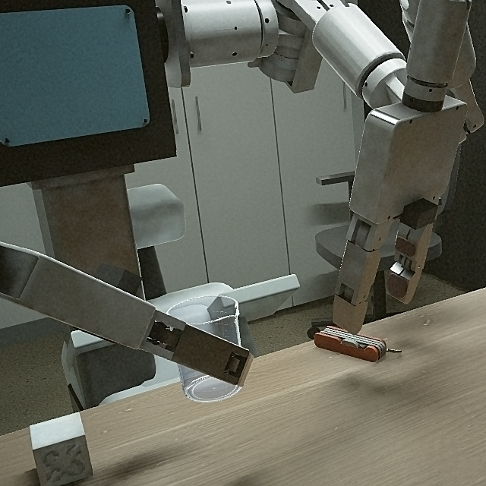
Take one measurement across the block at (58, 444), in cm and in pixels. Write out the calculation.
Physical size ≈ 7.2 cm
Edge pixels: (52, 419), (68, 482)
Size in pixels = sqrt((68 - 52)^2 + (482 - 419)^2) = 65 px
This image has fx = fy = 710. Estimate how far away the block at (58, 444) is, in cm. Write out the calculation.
Depth = focal length * physical size / size in pixels = 710 * 7.2 / 65 = 78.6 cm
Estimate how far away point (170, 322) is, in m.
0.62
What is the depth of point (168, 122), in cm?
108.4
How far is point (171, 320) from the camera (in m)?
0.62
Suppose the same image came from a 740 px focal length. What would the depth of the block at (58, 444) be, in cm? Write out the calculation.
Depth = focal length * physical size / size in pixels = 740 * 7.2 / 65 = 82.0 cm
